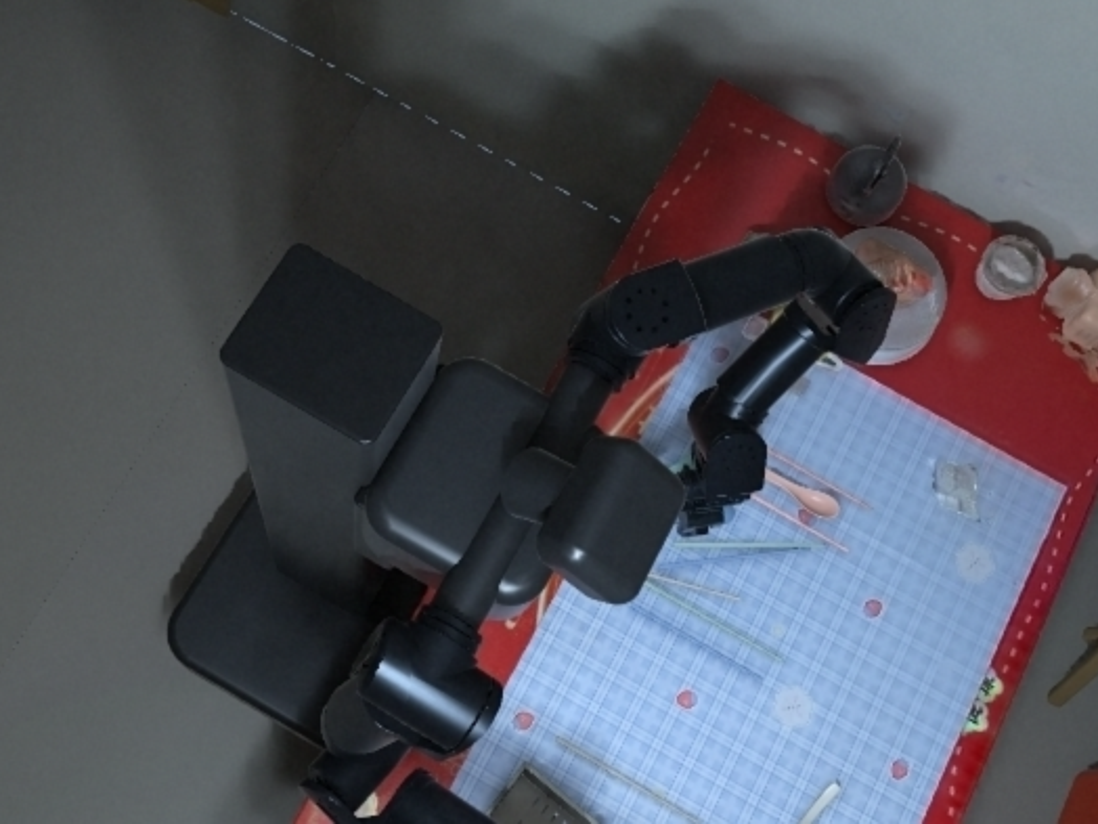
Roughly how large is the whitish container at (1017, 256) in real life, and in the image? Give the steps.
Real size ≈ 10.7 cm
Edges: (979, 267), (1045, 267)
Size in pixels = 1045 - 979 = 66 px
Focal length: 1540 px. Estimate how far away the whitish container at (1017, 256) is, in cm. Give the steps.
Depth = focal length * real size / size in pixels = 1540 * 10.7 / 66 = 249.7 cm
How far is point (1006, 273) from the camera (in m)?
2.404
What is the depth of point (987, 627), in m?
2.274
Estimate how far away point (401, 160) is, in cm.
319.8
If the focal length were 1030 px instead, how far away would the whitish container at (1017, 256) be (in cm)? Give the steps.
Depth = focal length * real size / size in pixels = 1030 * 10.7 / 66 = 167.0 cm
